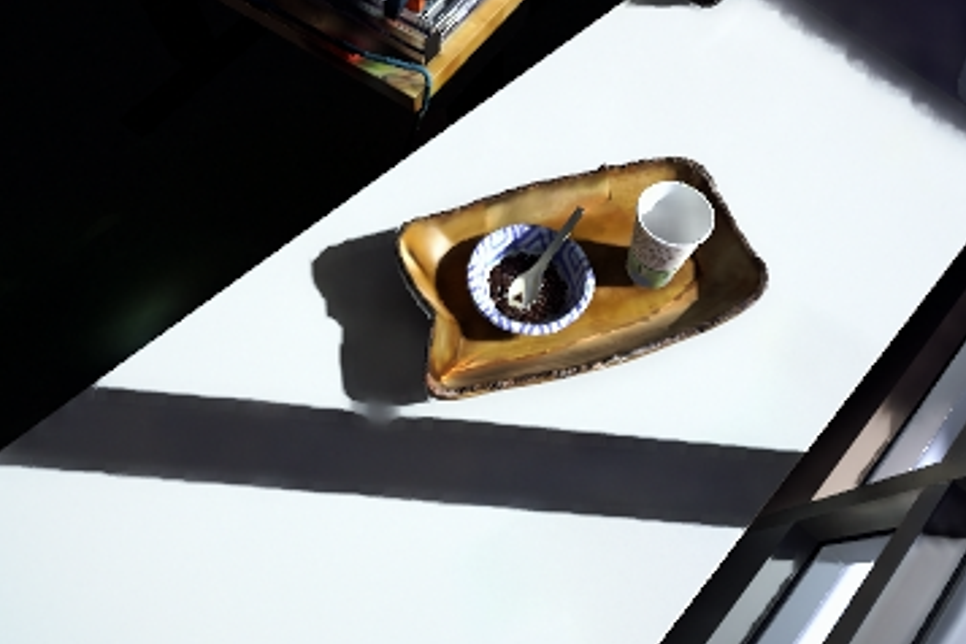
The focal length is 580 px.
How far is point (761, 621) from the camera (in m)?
0.893
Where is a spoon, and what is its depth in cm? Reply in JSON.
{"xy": [531, 293], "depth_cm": 71.3}
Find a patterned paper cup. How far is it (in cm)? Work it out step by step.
Position in the image: (656, 223)
Edges: (628, 266), (698, 190)
Size in the image = sqrt((698 - 628)^2 + (266 - 190)^2) = 103 px
Real size ≈ 11.7 cm
Depth = focal length * real size / size in the image = 580 * 11.7 / 103 = 65.9 cm
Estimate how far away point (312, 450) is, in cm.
64.8
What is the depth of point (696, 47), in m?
0.927
